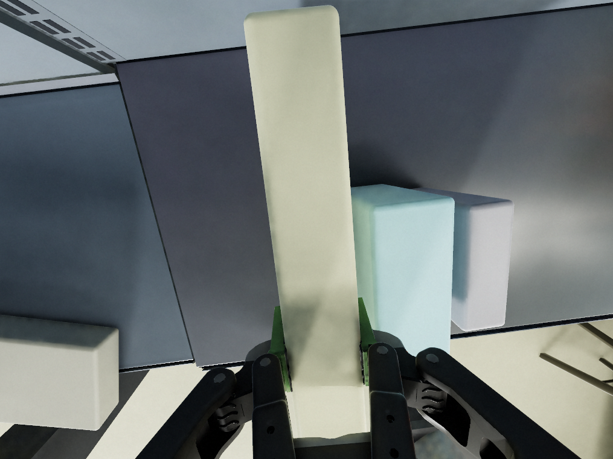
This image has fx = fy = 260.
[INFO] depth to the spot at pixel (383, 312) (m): 0.176
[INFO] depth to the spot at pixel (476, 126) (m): 0.276
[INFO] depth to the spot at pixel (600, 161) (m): 0.290
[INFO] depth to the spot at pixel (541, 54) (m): 0.261
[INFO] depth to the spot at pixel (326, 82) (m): 0.094
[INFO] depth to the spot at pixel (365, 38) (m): 0.252
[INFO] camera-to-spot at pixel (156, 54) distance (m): 0.245
